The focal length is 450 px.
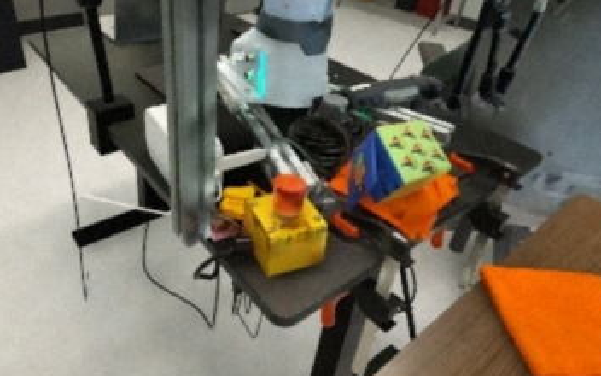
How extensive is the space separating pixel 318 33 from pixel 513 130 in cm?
63.0

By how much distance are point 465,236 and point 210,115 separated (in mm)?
1317

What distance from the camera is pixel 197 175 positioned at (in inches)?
19.02

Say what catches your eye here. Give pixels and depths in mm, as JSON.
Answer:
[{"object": "yellow emergency stop box", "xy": [275, 235], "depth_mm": 492}, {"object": "orange cloth", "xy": [538, 315], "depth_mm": 557}, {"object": "colourful cube", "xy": [407, 151], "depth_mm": 572}]

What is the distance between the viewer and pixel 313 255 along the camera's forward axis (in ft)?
1.75

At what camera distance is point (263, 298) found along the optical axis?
0.49 m

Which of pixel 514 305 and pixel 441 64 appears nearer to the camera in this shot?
pixel 514 305

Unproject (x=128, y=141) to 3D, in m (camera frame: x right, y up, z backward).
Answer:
(-0.286, 0.080, -0.699)

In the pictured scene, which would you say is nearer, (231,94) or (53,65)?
(231,94)

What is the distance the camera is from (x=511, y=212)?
4.011 ft

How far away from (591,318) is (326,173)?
34.4 cm

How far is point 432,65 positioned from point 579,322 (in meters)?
0.71

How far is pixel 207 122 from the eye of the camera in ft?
1.49

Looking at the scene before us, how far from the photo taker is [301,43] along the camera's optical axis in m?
0.68

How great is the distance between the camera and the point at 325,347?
91.2 cm

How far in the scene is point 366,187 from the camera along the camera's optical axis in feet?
1.87

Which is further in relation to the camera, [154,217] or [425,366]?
[154,217]

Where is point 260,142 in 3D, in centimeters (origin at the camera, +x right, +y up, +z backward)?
(-6.5, 7.0, -65.1)
